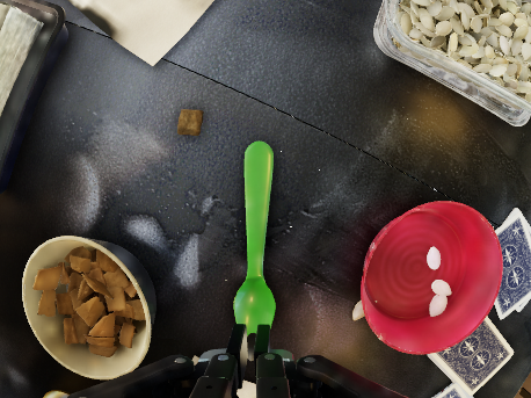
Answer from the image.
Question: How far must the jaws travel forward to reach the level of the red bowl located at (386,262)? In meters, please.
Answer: The red bowl located at (386,262): 0.089 meters.

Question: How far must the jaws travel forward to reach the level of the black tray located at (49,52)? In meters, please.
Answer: The black tray located at (49,52): 0.065 meters.

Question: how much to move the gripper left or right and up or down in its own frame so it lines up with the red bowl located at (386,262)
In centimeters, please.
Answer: Go 10.5 centimeters to the right and 2.3 centimeters up.

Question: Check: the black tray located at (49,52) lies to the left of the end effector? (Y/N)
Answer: Y

